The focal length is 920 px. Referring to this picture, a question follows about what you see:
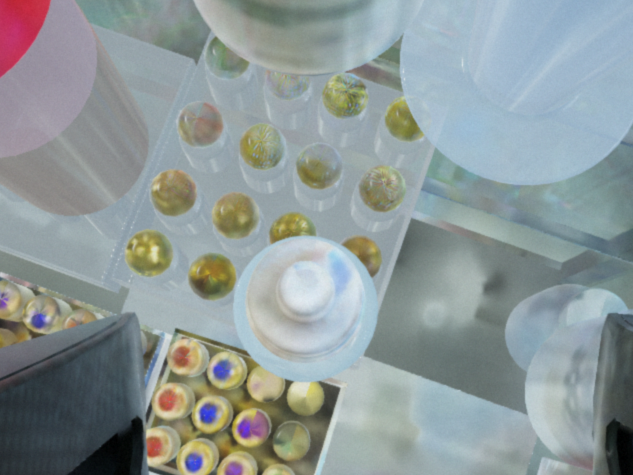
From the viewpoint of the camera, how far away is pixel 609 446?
0.089 m

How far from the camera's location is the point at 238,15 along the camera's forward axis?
0.183 metres

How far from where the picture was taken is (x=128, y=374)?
0.086 metres

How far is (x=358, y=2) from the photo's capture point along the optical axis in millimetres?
171

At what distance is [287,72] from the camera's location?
20.6 cm

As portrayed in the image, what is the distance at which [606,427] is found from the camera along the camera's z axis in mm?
89

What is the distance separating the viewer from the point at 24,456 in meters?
0.060

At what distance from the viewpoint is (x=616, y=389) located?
0.088m

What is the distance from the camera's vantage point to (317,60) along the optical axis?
0.198m

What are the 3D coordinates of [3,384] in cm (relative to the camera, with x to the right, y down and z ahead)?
(-1.9, 0.9, 5.7)

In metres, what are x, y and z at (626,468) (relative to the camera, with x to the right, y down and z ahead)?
(0.030, 0.023, 0.091)
